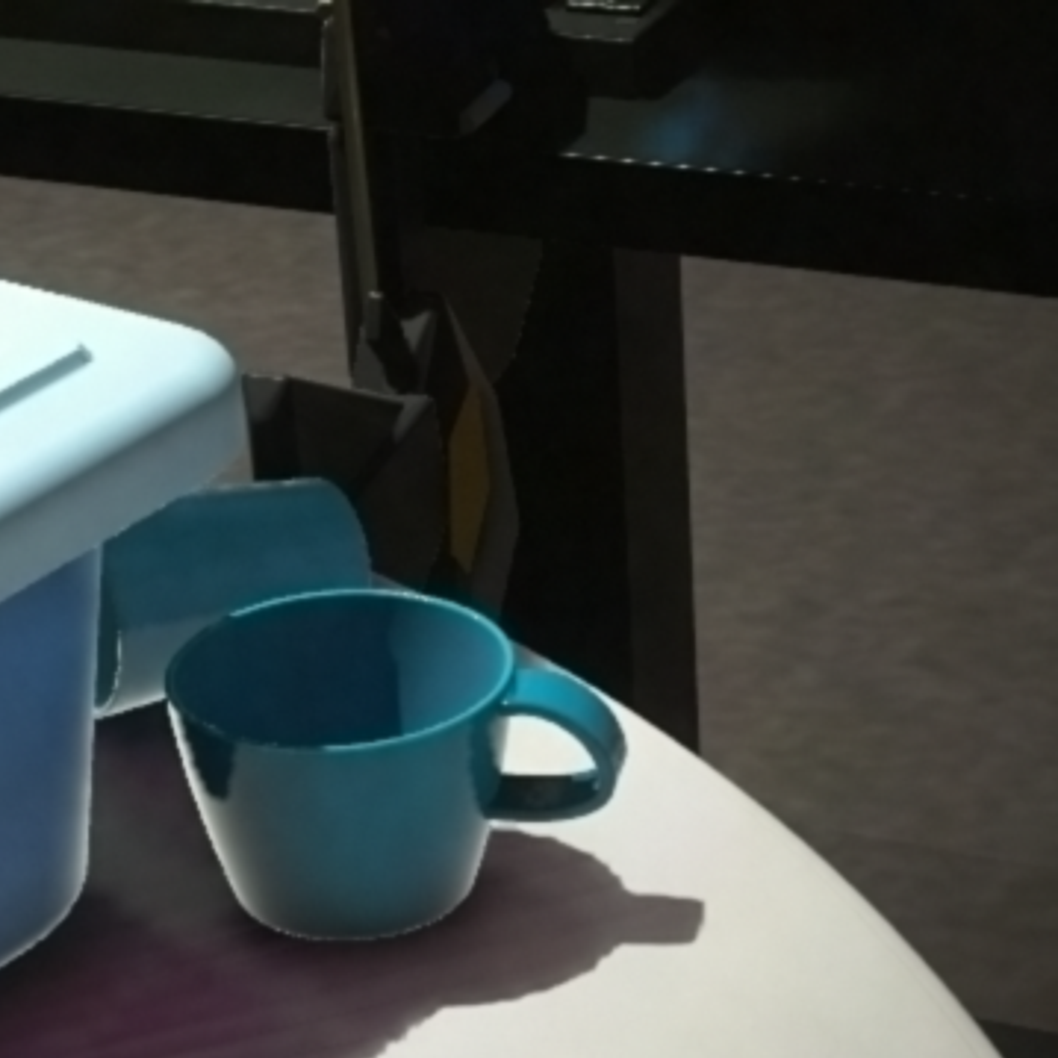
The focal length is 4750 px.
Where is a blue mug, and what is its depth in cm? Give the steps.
Position in the image: (399, 773)
Edge pixels: (200, 812), (583, 684)
Apparent size = √((583 − 200)² + (812 − 684)²) = 404 px
Physical size ≈ 6.6 cm
Depth = focal length × physical size ÷ apparent size = 4750 × 6.6 ÷ 404 = 77.6 cm
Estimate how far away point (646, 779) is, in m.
0.829
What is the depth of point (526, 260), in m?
1.302
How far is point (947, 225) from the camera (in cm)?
116.4
